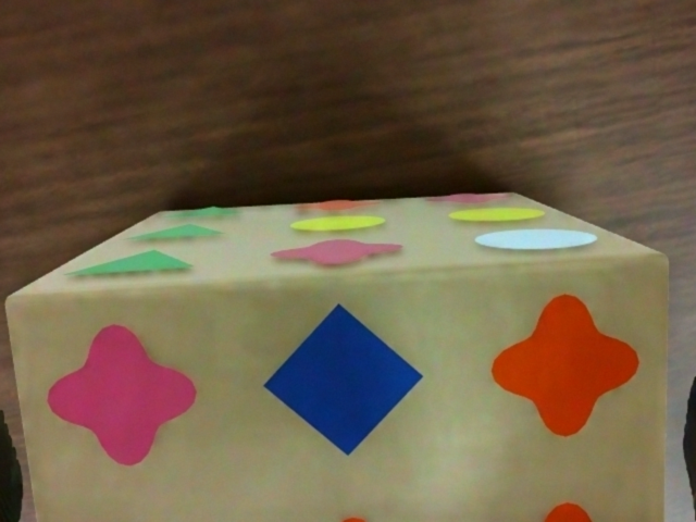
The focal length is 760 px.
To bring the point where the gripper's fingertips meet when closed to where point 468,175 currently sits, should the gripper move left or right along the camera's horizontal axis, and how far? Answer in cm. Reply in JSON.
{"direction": "right", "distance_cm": 1.8}

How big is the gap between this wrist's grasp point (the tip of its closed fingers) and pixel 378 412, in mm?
34

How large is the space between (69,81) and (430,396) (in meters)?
0.079

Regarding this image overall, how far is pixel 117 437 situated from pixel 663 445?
0.047 m

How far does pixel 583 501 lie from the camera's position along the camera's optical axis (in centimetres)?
6.6

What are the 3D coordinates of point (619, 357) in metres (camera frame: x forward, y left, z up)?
(0.064, -0.023, -0.008)

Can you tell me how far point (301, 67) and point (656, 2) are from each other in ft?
0.175

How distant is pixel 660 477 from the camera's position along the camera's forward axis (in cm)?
6.6

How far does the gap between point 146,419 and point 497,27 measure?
79mm

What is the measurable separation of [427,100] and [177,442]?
0.069m

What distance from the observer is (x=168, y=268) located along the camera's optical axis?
68 mm

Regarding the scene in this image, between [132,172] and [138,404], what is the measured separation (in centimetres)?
6.1

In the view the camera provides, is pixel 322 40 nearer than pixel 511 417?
No

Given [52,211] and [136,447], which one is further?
[52,211]

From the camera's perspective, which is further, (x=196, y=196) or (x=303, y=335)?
(x=196, y=196)

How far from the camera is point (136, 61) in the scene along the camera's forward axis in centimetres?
11.4

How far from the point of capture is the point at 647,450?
0.215 ft

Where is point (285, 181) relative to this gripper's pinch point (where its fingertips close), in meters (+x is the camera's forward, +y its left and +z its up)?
(0.019, 0.010, 0.032)

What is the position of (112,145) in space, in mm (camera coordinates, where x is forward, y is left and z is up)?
(116, 36, 18)

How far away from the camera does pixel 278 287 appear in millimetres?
63

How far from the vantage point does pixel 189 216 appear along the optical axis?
0.106m

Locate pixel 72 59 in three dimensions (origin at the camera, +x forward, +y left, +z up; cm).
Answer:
(11.3, 4.1, 3.0)

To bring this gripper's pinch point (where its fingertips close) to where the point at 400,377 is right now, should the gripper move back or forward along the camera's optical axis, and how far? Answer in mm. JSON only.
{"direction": "back", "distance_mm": 34}

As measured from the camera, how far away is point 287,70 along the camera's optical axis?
11.4 centimetres

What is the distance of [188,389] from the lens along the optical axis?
0.064 meters
